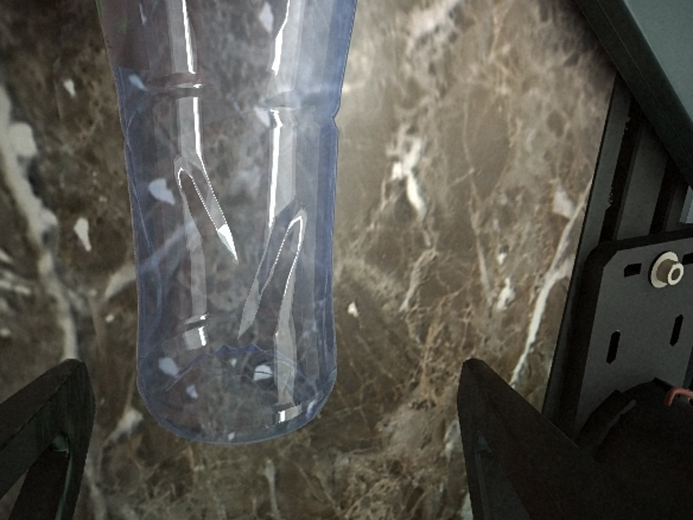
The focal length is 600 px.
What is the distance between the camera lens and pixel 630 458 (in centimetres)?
25.4

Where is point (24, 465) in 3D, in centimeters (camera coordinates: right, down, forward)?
(-5.1, 3.3, 9.3)

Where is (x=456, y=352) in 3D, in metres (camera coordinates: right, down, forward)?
(0.042, 0.035, 0.234)

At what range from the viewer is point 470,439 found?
0.118 m

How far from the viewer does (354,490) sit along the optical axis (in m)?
0.233

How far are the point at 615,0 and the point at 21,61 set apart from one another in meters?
0.173

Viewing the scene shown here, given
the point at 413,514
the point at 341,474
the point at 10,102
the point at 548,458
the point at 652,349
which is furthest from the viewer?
the point at 652,349

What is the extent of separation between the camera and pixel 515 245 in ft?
0.752

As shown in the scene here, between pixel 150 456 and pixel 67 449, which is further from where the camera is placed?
pixel 150 456

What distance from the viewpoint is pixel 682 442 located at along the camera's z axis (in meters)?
0.247

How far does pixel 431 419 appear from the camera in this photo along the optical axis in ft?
0.787

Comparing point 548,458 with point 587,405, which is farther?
point 587,405

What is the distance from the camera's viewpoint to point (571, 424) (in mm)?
269

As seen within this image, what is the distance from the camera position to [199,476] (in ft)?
0.649

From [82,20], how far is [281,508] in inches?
6.82

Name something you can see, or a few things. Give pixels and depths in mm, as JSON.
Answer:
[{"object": "clear bluish plastic bottle", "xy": [228, 303], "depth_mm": 126}]

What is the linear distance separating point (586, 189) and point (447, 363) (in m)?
0.087

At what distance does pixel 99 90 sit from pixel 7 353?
74 millimetres
